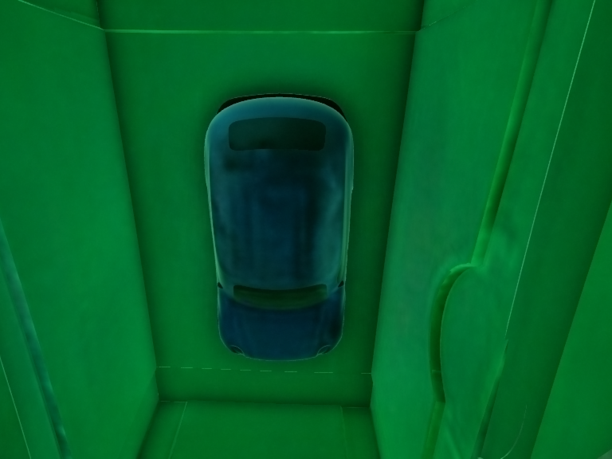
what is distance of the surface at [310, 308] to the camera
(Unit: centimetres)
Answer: 9.8 centimetres.
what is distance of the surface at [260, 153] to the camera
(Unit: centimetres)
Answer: 7.9 centimetres.
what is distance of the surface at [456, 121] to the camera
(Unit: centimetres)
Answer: 7.0 centimetres.
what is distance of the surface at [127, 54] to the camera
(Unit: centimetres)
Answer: 9.1 centimetres.
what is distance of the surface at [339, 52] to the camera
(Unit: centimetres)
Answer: 9.1 centimetres.
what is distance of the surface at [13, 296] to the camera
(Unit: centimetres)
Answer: 6.4 centimetres.
